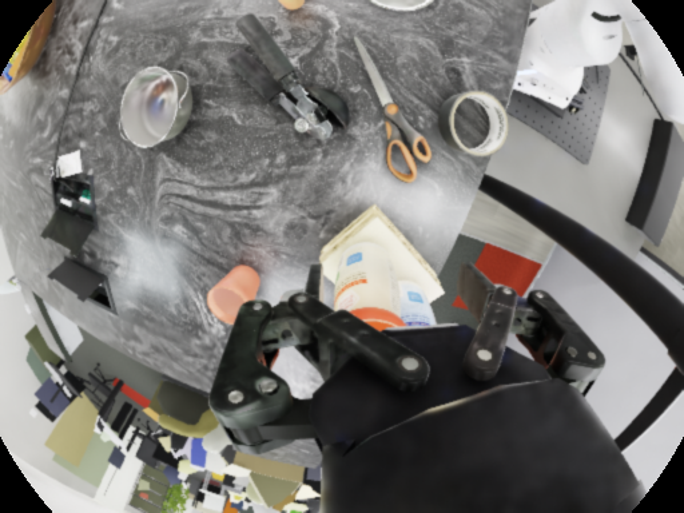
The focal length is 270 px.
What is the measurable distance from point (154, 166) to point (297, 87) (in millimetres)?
291

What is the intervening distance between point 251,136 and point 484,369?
15.12 inches

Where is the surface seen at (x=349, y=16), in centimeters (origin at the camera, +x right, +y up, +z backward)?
(1.0, 32.1, -25.5)

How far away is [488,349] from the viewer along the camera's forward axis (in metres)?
0.07

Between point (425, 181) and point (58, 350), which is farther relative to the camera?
point (58, 350)

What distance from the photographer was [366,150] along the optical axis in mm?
345

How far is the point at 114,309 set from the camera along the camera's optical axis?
53.4cm

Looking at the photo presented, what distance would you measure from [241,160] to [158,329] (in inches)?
19.36

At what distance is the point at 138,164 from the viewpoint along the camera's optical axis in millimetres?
359

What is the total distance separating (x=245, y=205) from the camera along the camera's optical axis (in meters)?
0.39

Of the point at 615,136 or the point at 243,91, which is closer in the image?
the point at 243,91

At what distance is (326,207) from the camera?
0.39 m

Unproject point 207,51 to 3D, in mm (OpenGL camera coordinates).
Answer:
(-199, 304, -276)

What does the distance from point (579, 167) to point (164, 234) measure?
947 millimetres

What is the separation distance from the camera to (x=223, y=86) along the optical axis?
0.999 ft

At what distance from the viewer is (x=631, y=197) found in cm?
45.8

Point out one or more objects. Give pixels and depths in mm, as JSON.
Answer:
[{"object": "white tag", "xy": [67, 160], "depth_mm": 332}, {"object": "tape", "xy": [500, 112], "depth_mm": 268}, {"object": "small silver metal pot", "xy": [147, 95], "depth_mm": 299}, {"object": "can opener", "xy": [325, 100], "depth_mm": 290}, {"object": "orange cup", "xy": [241, 291], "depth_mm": 375}, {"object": "cream-coloured canister", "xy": [374, 271], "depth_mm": 275}]

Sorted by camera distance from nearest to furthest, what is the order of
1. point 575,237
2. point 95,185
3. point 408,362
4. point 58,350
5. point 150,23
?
point 408,362 → point 575,237 → point 150,23 → point 95,185 → point 58,350
